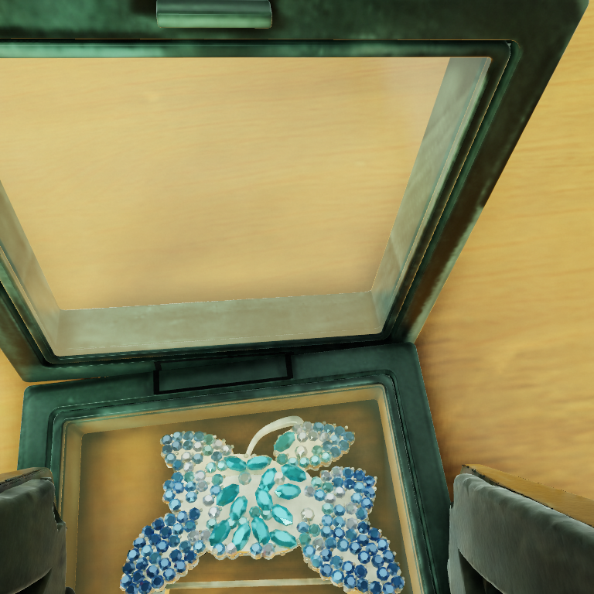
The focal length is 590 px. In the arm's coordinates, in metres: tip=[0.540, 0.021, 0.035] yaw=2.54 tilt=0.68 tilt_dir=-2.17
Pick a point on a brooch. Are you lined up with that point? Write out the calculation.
Brooch: at (343, 505)
Where the gripper would land if it went straight down: (262, 517)
Offset right in the image ≈ 0.012 m
Offset up in the image ≈ 0.002 m
Image right, in the arm's axes = (cos(yaw), sin(yaw)) = (cos(2.54), sin(2.54)) = (-0.824, 0.566)
Image up, in the arm's axes = (-sin(yaw), cos(yaw)) = (-0.566, -0.824)
Move = offset right · image right + offset up · image up = 0.012 · (-0.824, 0.566) + 0.002 · (-0.566, -0.824) = (-0.011, 0.005) m
New position = tip + move = (0.540, 0.021) + (-0.011, 0.005) = (0.529, 0.026) m
Distance to move = √((-0.011)² + 0.005²) = 0.012 m
Lined up (within 0.02 m)? 0.012 < 0.02, so yes
